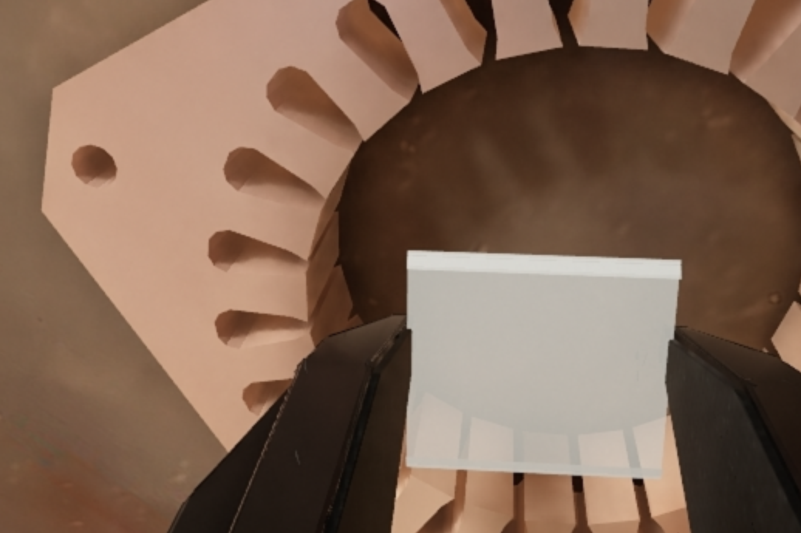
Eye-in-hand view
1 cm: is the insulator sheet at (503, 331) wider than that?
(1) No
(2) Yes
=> (2)
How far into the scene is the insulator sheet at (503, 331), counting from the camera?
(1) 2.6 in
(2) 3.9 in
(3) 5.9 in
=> (2)
